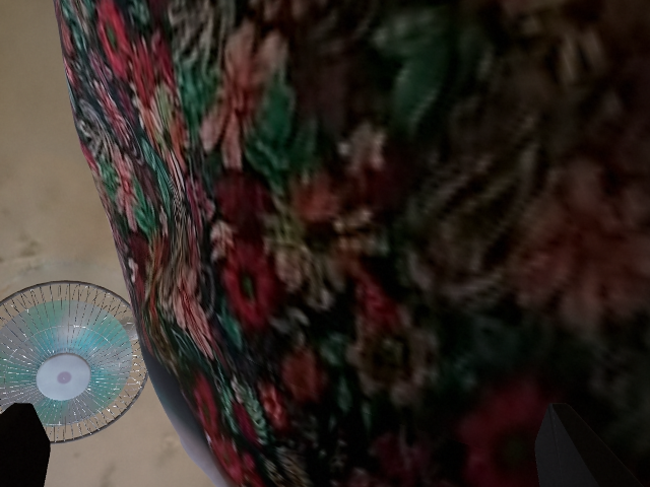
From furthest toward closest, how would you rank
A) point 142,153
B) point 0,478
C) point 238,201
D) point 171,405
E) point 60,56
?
point 60,56
point 171,405
point 142,153
point 238,201
point 0,478

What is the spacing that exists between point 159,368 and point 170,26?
0.130 metres

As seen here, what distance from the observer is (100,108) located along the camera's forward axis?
0.834ft

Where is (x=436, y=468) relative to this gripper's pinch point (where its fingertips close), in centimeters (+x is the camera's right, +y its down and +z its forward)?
(3.0, 1.7, 2.6)

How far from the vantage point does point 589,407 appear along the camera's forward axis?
0.142 meters

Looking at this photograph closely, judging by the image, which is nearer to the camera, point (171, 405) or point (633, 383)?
point (633, 383)

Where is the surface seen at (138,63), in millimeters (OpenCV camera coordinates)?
(-56, -54, 201)

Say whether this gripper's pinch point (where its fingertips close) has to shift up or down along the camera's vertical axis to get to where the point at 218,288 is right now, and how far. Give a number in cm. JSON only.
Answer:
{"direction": "up", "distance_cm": 2.1}

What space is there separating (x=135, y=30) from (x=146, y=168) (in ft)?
0.181

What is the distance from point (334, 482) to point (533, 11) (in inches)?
4.55

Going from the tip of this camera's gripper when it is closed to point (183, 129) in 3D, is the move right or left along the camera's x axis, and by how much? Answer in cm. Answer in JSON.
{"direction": "left", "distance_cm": 3.2}

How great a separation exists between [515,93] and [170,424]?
1605 mm

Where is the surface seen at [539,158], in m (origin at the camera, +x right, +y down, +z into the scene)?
(0.046, -0.018, 0.143)

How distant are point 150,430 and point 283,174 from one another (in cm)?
158.2

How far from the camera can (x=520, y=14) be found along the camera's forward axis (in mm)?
144

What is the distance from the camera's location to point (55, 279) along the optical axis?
1.634 meters

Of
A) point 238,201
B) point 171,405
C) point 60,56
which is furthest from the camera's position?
point 60,56

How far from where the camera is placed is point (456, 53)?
146mm

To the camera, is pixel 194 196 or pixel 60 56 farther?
pixel 60 56

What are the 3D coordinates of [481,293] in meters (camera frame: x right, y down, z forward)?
(0.034, 0.011, 0.144)

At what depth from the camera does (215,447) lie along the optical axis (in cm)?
21.3

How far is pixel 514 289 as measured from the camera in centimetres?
14.3

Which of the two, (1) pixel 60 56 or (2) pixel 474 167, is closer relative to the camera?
(2) pixel 474 167

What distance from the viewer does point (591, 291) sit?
142 mm

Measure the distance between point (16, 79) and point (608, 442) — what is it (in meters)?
1.838

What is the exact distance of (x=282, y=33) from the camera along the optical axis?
6.11 inches

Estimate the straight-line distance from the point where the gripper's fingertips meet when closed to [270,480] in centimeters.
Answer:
7.1
